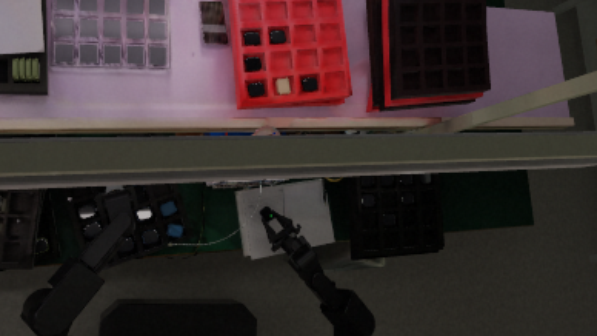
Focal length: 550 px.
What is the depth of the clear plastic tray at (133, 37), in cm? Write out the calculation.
True size ≈ 30.5 cm
Opposite edges: (50, 26), (170, 28)
Size in pixels = √((170 − 50)² + (28 − 26)²) = 120 px
Depth = focal length × true size ÷ size in pixels = 550 × 30.5 ÷ 120 = 139.8 cm
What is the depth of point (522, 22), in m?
1.987
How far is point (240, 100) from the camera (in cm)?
149.7
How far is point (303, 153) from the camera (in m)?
0.644
